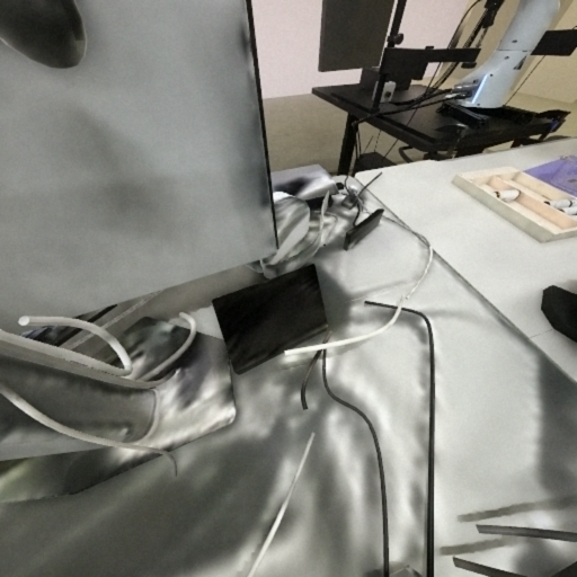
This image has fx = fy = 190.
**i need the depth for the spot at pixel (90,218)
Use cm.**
15.7

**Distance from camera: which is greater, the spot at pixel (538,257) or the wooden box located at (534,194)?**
wooden box located at (534,194)

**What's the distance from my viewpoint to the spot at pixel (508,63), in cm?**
66.0

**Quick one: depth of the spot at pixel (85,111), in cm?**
11.7

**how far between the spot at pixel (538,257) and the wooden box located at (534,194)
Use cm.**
28.7

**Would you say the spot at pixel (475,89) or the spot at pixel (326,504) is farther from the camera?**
spot at pixel (475,89)

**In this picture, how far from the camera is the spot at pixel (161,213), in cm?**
17.8

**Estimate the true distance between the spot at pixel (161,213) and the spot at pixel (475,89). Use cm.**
124.0

